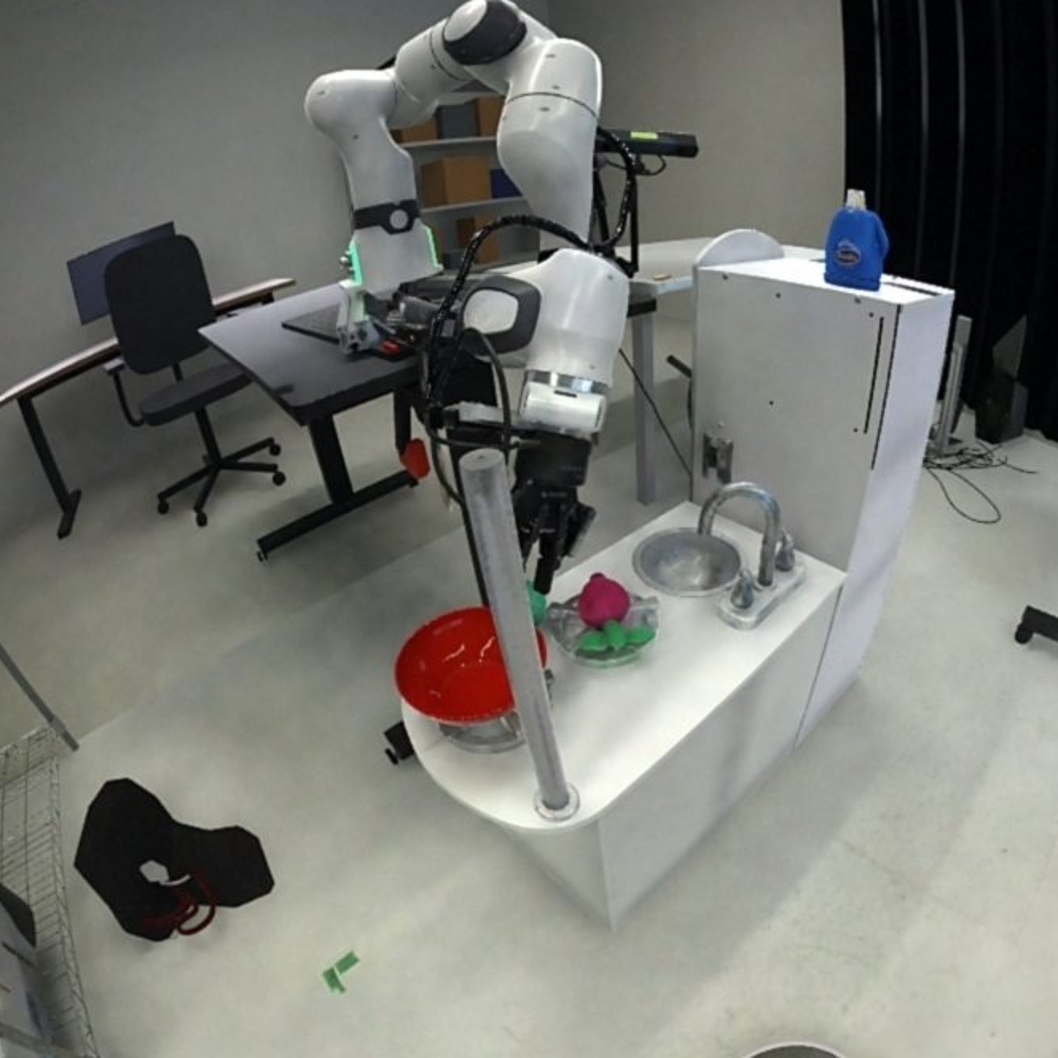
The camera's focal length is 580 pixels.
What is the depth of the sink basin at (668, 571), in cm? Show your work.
Real size ≈ 16.5 cm
Edges: (632, 562), (748, 562)
Apparent size = 748 - 632 = 116 px
Distance = focal length · real size / apparent size = 580 · 16.5 / 116 = 82.5 cm
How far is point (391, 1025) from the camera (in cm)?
62.0
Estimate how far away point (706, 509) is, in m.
0.679
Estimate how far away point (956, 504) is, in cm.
170.0
